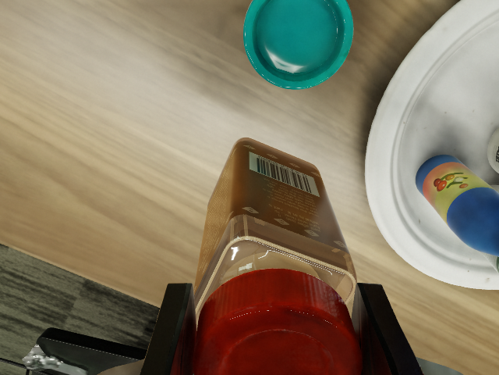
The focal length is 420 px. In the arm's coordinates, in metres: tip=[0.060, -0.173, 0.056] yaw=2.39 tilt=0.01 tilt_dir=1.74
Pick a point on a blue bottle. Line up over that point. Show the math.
Blue bottle: pixel (467, 216)
Where the gripper would land: (271, 285)
Error right in the picture ≈ 0.110 m
Error up in the picture ≈ -0.027 m (measured in the arm's xy plane; from this camera angle, the point appears above the landing spot)
Picture right, in the arm's axes = (cos(yaw), sin(yaw)) = (cos(2.39), sin(2.39)) = (-0.731, 0.683)
Picture up, in the arm's axes = (-sin(yaw), cos(yaw)) = (-0.683, -0.731)
Move = error right × picture right + error up × picture up = 0.110 × (-0.731, 0.683) + (-0.027) × (-0.683, -0.731) = (-0.062, 0.095) m
Goal = tip + move = (0.060, -0.173) + (-0.062, 0.095) = (-0.002, -0.078) m
Distance to move = √((-0.062)² + 0.095²) = 0.113 m
Lined up already (within 0.02 m)? 0.113 ≥ 0.02, so no
